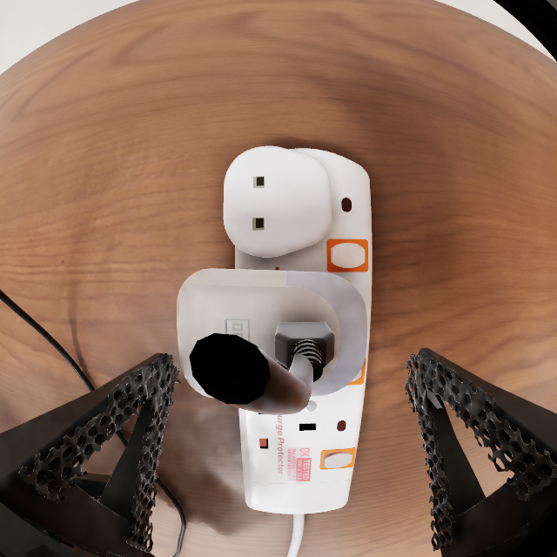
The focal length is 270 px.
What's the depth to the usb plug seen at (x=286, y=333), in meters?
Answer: 0.068 m.
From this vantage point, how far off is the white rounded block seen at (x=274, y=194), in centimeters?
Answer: 11.5 cm.
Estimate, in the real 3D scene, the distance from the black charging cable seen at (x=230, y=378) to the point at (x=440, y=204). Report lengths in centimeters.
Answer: 16.5 cm.
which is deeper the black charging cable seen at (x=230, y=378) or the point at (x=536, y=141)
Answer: The point at (x=536, y=141).
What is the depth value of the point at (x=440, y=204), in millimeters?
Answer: 139 mm.
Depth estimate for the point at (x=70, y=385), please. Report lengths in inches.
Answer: 6.1 in.
